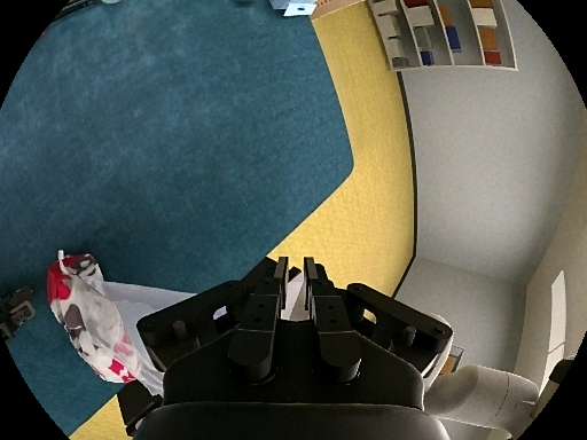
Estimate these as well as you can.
Query: Find which of the spot at column 99, row 144 and the spot at column 181, row 364 lies farther from the camera.
Result: The spot at column 99, row 144
Query: From this vantage point, how far off is the spot at column 273, row 2 in millimetres?
Result: Roughly 309 millimeters
Query: Which sits further from the lens, the spot at column 307, row 411 or the spot at column 326, row 163?
Result: The spot at column 326, row 163
Query: dist the spot at column 326, row 163 to the spot at column 273, row 2 in millimetres?
Result: Roughly 438 millimeters
Query: Out of the spot at column 65, row 299 and the spot at column 250, row 217, which is closer in?
Result: The spot at column 65, row 299
Query: What distance separates the spot at column 65, row 299 from the spot at column 181, row 364 in millimetres?
Result: Roughly 215 millimeters
